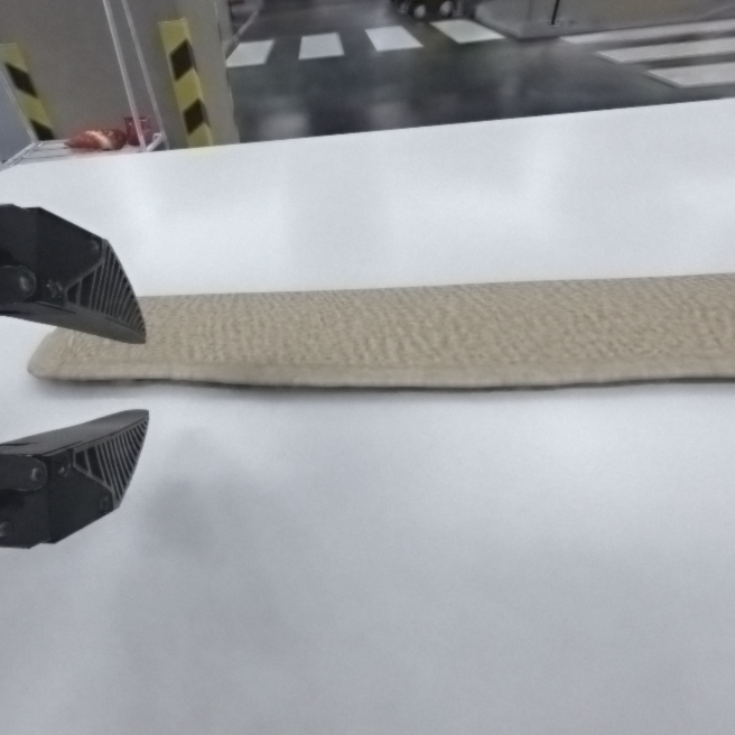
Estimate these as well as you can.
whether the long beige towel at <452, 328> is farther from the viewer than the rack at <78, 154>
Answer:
nope
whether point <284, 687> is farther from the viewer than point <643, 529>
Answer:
nope
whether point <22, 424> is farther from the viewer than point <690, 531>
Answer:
yep
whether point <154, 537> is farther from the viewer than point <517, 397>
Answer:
nope
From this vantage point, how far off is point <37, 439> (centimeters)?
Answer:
12.9 cm
